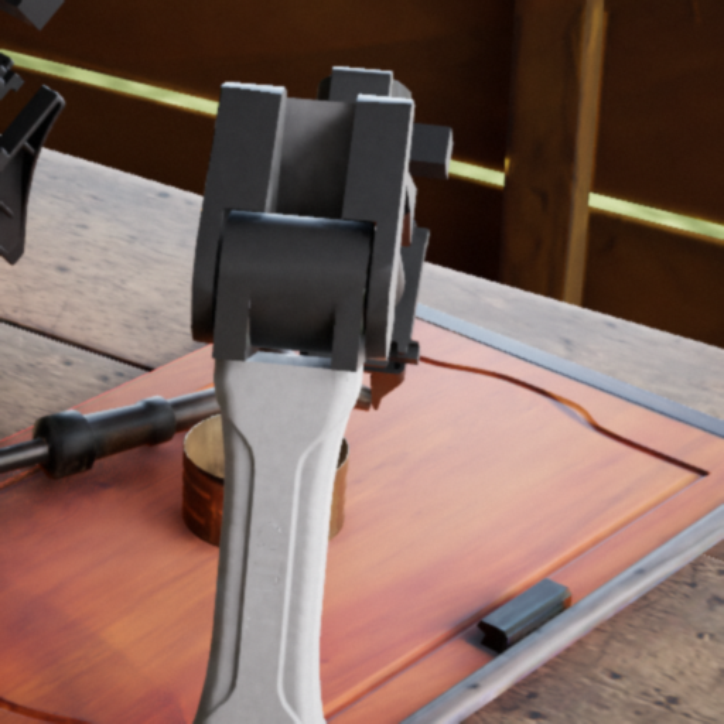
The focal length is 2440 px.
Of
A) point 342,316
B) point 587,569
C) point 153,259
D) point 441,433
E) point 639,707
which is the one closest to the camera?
point 342,316

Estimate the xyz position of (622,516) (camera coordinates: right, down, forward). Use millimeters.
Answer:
(177, 105, 1657)

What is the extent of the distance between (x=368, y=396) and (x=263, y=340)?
0.475 metres

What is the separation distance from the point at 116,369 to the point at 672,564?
0.484 metres

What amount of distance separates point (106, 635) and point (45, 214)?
0.696 metres

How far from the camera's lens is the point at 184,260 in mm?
2036

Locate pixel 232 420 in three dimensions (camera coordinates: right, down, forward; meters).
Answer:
(-0.059, 0.027, 1.106)

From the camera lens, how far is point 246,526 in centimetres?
111.1

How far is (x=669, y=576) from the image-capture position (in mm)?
1625

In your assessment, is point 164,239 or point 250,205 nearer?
point 250,205

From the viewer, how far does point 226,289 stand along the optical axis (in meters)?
1.098

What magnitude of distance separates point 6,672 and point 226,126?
1.496ft

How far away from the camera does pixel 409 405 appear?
1787 mm

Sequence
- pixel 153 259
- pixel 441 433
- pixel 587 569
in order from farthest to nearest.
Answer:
pixel 153 259
pixel 441 433
pixel 587 569

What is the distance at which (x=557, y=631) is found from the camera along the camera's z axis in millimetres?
1505

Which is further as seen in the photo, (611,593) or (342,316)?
(611,593)

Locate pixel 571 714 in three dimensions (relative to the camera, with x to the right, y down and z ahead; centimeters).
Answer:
(12.7, 21.3, 147.6)

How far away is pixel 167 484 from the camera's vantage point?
165.9cm

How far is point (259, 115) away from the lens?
112.9cm

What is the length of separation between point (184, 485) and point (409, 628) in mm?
191

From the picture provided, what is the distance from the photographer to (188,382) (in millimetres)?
1798

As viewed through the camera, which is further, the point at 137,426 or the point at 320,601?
the point at 137,426

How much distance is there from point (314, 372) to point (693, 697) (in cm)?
49.9
